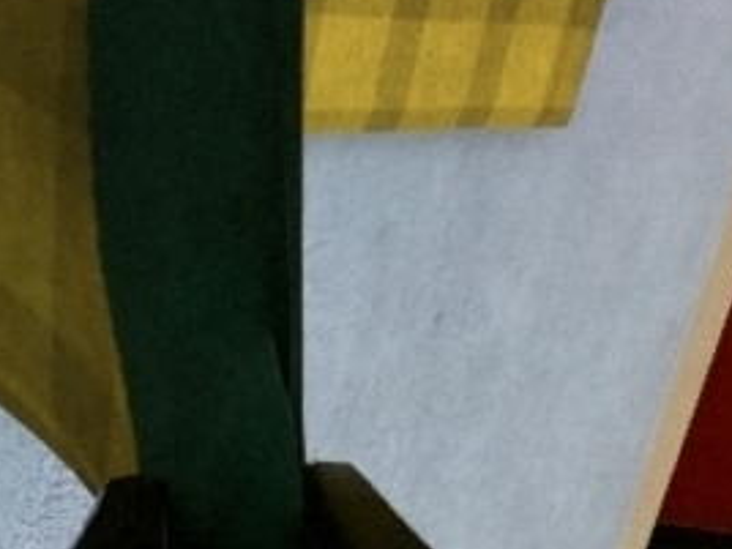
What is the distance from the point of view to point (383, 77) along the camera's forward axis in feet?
1.158

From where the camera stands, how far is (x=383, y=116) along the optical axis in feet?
1.178

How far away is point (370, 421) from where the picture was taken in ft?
1.389

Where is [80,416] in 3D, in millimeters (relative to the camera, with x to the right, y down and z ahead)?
(-35, 17, 138)

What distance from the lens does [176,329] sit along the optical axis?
0.104m

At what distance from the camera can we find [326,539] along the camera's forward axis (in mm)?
92

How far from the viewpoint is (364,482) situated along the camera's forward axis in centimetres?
10.4

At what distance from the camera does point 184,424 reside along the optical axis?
0.098 m

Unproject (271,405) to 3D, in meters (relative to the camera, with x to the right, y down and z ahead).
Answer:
(-0.008, 0.011, 0.099)

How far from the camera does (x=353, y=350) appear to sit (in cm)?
40.3

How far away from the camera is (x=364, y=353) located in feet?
1.336
